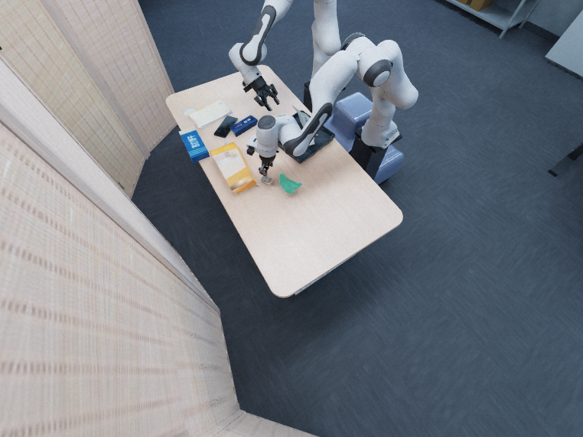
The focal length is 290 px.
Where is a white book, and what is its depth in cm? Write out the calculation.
Location: (205, 117)
Opposite edges: (193, 122), (226, 105)
Size in pixels = √((226 − 193)² + (122 − 105)²) = 37 px
Actual size ≈ 21.5 cm
Distance = focal length × actual size / size in pixels = 290 × 21.5 / 37 = 168.5 cm
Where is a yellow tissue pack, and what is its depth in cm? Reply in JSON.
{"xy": [240, 178], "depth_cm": 135.4}
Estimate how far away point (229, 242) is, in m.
2.006
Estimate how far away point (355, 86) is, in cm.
297.2
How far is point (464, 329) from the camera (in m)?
1.753
